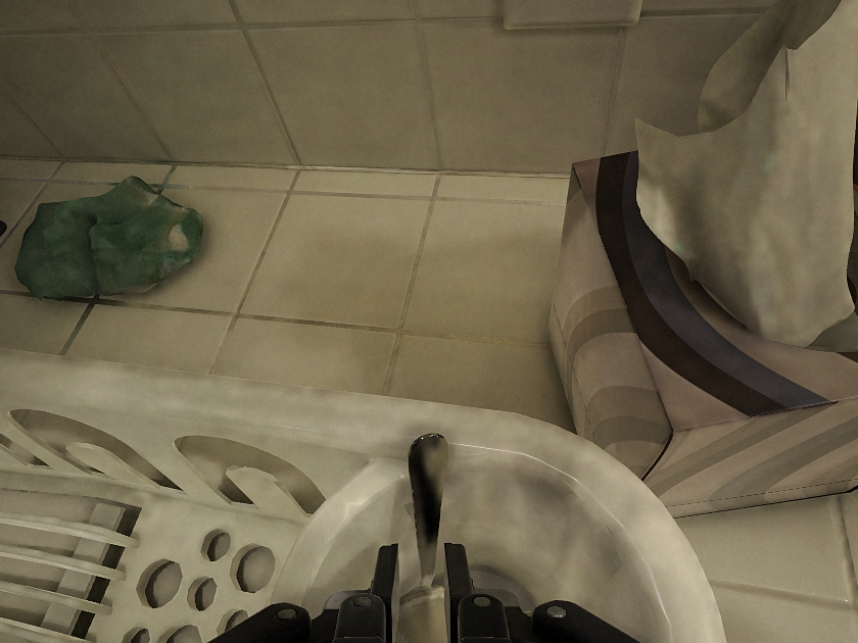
what sideways move puts the gripper in line with the green cloth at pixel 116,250, in cm?
Left 21.0 centimeters

what sideways move puts the gripper in line with the spot at pixel 584,127, in cm?
Right 10.2 centimeters

what sideways move puts the gripper in line with the spot at pixel 204,372, in cm?
Left 13.3 centimeters

